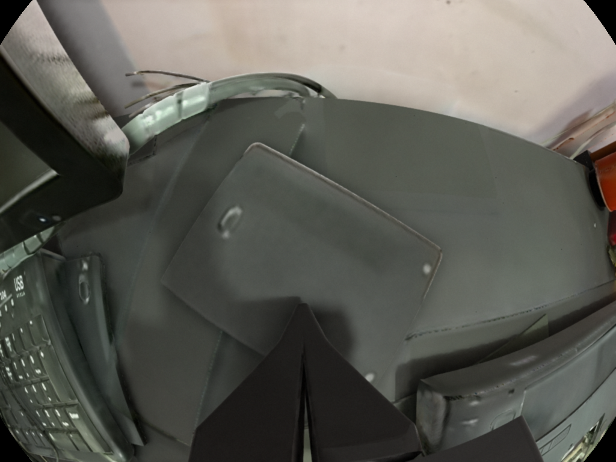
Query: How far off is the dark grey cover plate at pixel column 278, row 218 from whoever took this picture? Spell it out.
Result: One hundred twenty-two millimetres
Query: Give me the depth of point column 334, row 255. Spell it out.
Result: One hundred nineteen millimetres
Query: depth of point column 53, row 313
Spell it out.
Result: Eighty-four millimetres
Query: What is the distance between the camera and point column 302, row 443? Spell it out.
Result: Sixty-seven millimetres
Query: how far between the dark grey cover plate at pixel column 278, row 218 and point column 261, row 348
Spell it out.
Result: Sixty-four millimetres
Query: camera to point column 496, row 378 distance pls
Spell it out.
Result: Seventy-six millimetres
